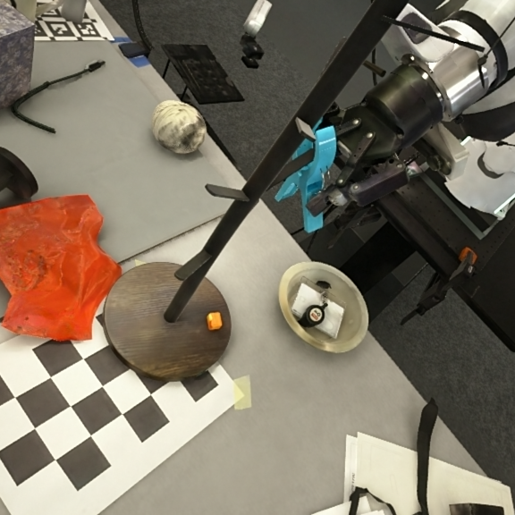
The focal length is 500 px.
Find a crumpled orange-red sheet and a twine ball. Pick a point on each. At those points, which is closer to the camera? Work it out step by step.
Crumpled orange-red sheet: pixel (37, 268), depth ≈ 59.5 cm
Twine ball: pixel (183, 131), depth ≈ 79.9 cm
Depths: 59.5 < 79.9
Answer: crumpled orange-red sheet
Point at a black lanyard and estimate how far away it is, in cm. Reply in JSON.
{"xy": [424, 451], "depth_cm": 74.4}
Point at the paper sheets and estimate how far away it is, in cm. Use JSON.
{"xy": [376, 474], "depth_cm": 69.9}
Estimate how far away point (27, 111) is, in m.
0.747
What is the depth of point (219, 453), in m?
0.614
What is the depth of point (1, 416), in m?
0.527
